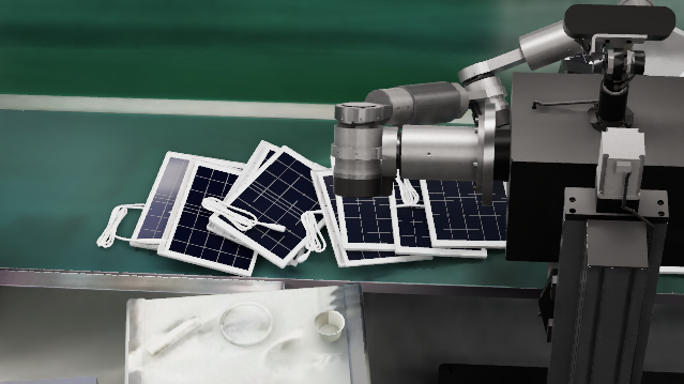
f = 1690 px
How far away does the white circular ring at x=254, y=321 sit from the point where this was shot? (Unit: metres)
2.64
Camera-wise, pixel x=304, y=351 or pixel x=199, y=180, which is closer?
pixel x=304, y=351
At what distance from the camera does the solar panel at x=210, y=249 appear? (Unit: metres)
2.92
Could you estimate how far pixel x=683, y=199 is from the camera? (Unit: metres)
2.45
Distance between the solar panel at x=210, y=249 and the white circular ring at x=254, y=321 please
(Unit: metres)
0.32
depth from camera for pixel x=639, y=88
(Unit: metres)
2.50
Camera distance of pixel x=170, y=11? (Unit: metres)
3.36
